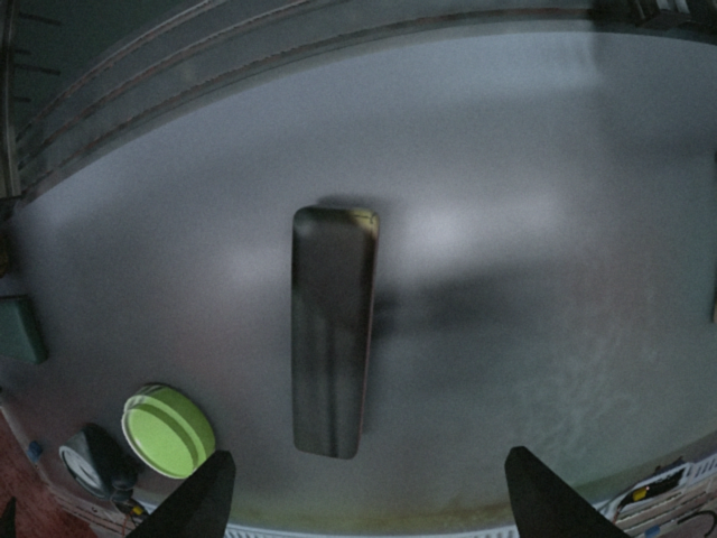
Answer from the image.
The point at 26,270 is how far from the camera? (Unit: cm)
Estimated at 24.8 cm.
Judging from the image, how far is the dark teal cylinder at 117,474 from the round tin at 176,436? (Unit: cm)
It comes to 13.9 cm.
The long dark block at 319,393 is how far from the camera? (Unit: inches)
The long dark block at 319,393 sits about 7.4 in away.
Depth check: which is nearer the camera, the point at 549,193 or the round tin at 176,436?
The point at 549,193 is closer to the camera.
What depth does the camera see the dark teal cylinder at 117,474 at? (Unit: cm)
The camera is 25.3 cm from the dark teal cylinder at 117,474.
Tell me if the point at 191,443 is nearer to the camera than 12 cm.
no
